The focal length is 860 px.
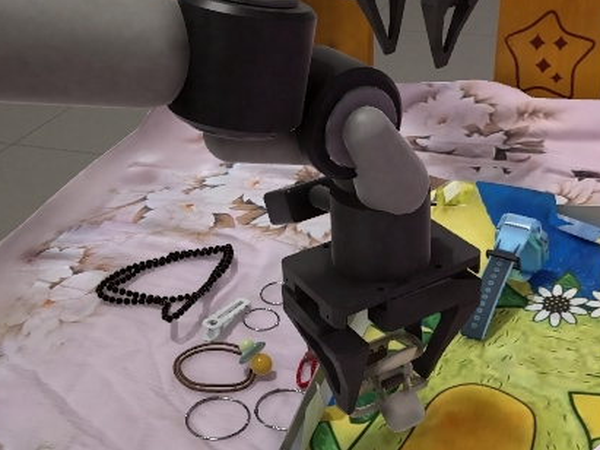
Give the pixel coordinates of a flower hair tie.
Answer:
[263, 367]

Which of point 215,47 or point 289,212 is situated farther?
point 289,212

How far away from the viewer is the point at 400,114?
43.3 cm

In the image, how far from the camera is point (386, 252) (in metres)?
0.47

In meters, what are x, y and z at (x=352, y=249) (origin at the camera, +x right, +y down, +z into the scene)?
(0.029, 0.013, 0.472)

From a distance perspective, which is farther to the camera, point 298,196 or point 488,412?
point 488,412

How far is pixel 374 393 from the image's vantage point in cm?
61.5

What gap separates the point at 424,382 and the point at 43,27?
1.057 ft

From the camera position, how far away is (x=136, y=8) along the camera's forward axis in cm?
36.8

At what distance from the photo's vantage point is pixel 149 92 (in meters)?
0.38

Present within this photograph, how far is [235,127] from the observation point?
383mm

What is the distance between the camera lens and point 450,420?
586 millimetres

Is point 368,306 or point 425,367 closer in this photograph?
point 368,306

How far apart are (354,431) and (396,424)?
0.185 ft

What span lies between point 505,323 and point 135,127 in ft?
5.99

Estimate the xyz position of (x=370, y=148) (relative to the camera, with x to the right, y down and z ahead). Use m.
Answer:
(0.033, -0.036, 0.409)

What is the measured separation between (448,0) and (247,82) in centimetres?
43.0

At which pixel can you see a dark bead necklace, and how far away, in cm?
[222,265], 76.8 cm

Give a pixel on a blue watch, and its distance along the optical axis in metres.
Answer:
(514, 252), 0.689 metres

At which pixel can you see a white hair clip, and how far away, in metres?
[209,336], 0.699 metres

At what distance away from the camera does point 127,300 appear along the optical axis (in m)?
0.73
